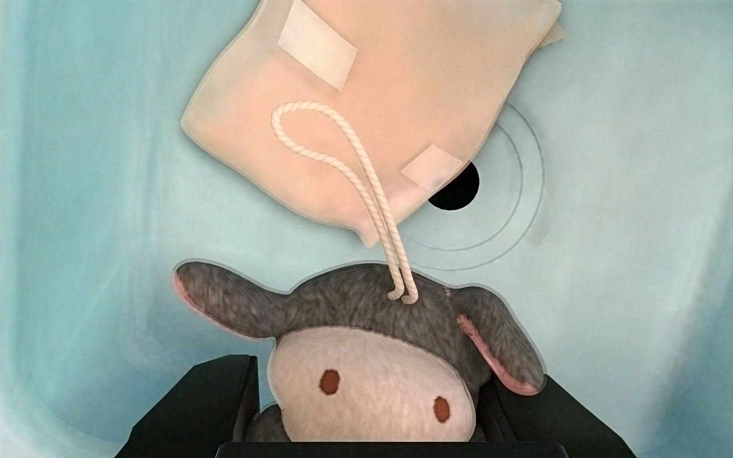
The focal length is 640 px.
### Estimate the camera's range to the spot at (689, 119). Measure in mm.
The range from the camera to the spot at (689, 119) is 191 mm.

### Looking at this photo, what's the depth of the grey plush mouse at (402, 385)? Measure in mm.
The image puts the grey plush mouse at (402, 385) at a depth of 96 mm.

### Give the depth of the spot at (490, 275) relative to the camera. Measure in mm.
From the lens, the spot at (490, 275) is about 204 mm away.

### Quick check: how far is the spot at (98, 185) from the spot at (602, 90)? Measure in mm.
Taking depth into account, the spot at (98, 185) and the spot at (602, 90) are 147 mm apart.

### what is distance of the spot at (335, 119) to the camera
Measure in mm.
The camera is separated from the spot at (335, 119) by 95 mm.

